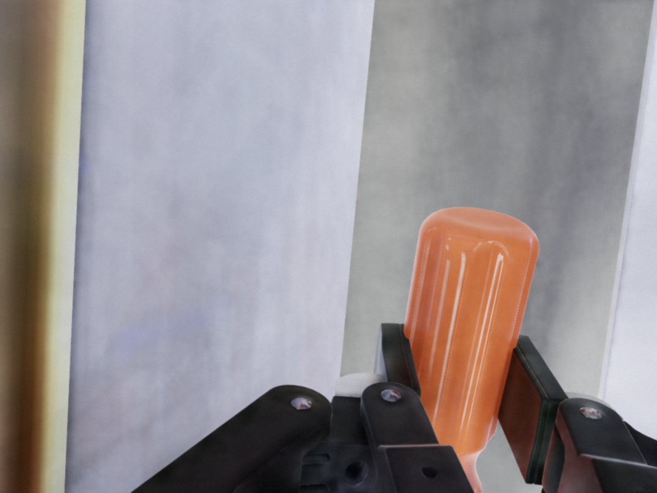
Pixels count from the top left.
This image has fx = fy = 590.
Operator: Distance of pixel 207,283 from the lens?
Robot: Around 0.133 m
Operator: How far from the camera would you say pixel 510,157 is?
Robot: Around 0.283 m
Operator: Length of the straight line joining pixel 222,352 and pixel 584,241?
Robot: Around 0.194 m
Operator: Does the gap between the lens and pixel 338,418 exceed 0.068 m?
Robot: Yep
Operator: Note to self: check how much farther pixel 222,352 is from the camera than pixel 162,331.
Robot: Around 0.021 m
